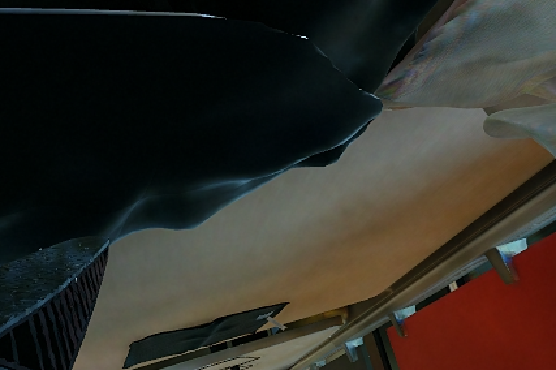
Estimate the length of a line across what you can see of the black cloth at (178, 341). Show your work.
True span: about 31.4 cm
Endpoints: (127, 354), (273, 318)
Span in pixels = sqrt((273 - 127)^2 + (354 - 318)^2) = 150 px
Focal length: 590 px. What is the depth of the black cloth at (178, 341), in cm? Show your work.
Depth = focal length * true span / span in pixels = 590 * 31.4 / 150 = 123.5 cm
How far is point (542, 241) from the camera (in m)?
0.992
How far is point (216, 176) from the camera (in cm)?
23.4
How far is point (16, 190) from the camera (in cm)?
18.7
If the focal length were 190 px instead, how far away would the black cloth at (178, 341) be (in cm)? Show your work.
Depth = focal length * true span / span in pixels = 190 * 31.4 / 150 = 39.8 cm
